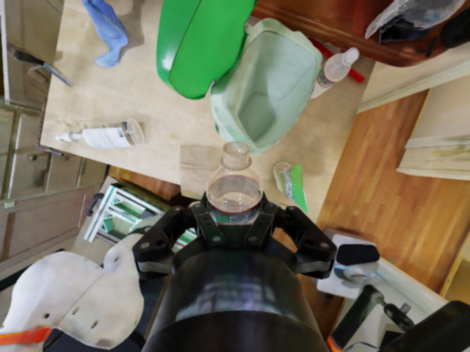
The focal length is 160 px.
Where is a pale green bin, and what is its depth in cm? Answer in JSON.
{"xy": [261, 74], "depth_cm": 48.0}
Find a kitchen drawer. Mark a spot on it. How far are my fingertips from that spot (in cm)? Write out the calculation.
Where the fingertips would meet: at (234, 195), depth ≈ 21.1 cm
Kitchen drawer: at (23, 164), depth ≈ 86.7 cm
Ahead = object depth - fingertip depth = 86.7 - 21.1 = 65.6 cm
Right of the fingertips ≈ -114.2 cm
Down from the fingertips ≈ -8.6 cm
Distance = sqrt(ahead^2 + right^2 + down^2) = sqrt(65.6^2 + (-114.2)^2 + (-8.6)^2) = 132.0 cm
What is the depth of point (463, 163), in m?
1.094
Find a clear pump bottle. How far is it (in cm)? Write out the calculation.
Location: (99, 133)
Opposite edges: (105, 119), (106, 148)
Size in pixels = sqrt((106 - 105)^2 + (148 - 119)^2) = 29 px
True size ≈ 9.5 cm
Depth = focal length * true size / size in pixels = 160 * 9.5 / 29 = 52.4 cm
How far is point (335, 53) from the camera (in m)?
0.553
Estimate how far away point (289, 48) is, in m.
0.367
